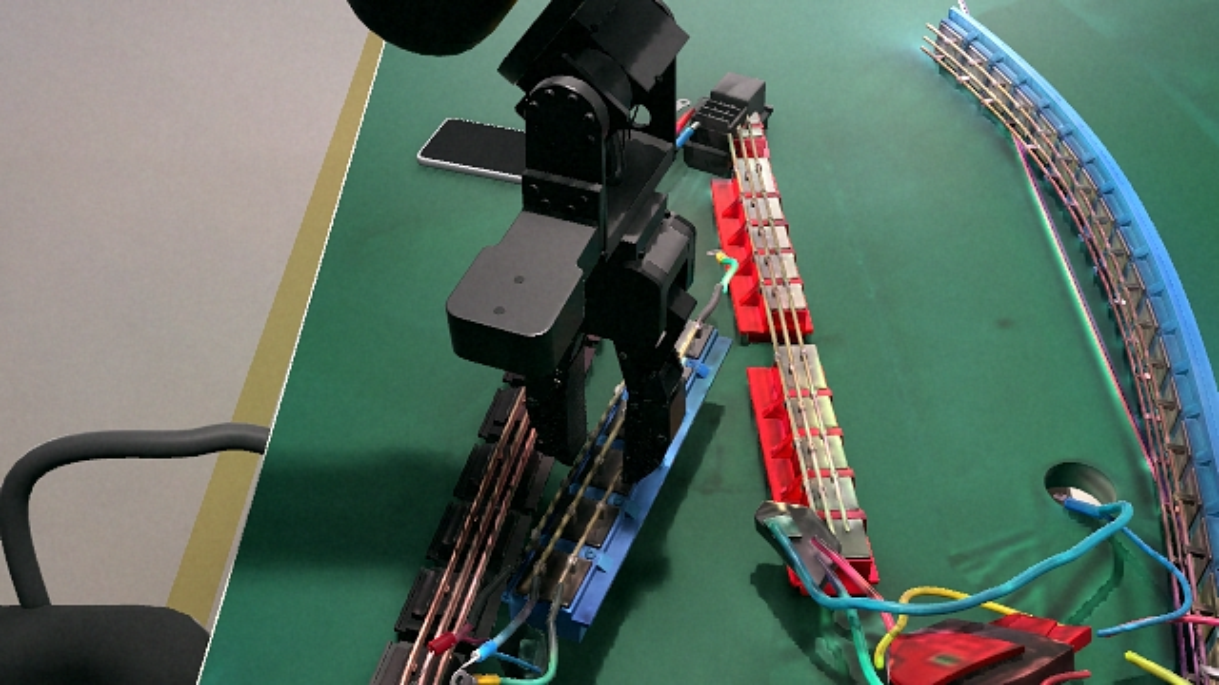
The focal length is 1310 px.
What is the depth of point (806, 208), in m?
1.093
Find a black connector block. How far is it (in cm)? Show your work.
Position in the image: (745, 97)
Endpoints: (687, 165), (764, 82)
Size in the image = sqrt((764 - 687)^2 + (165 - 82)^2) = 113 px
True size: about 10.1 cm
Distance from the camera = focal length * true size / size in the image = 1310 * 10.1 / 113 = 117.1 cm
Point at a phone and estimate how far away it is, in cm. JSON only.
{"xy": [469, 139], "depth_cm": 115.6}
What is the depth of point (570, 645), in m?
0.758
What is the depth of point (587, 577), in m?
0.709
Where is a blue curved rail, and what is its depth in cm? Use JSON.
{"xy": [979, 63], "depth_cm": 120.9}
